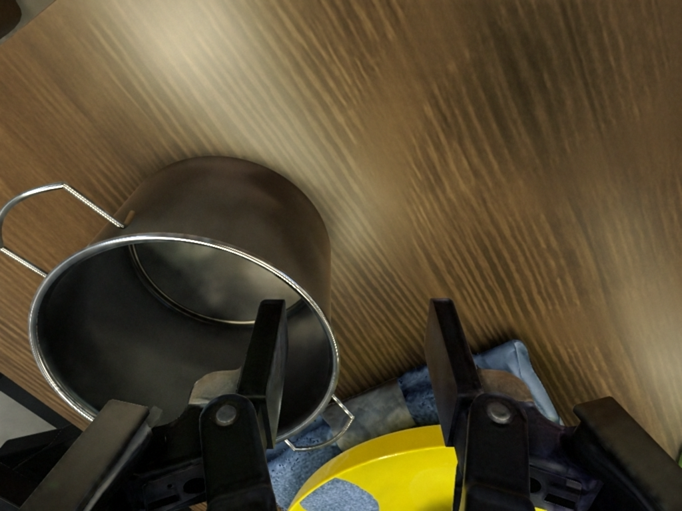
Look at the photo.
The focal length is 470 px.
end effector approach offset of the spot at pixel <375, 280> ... 0.063 m
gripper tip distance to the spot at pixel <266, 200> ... 0.051 m
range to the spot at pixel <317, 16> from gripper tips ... 0.102 m
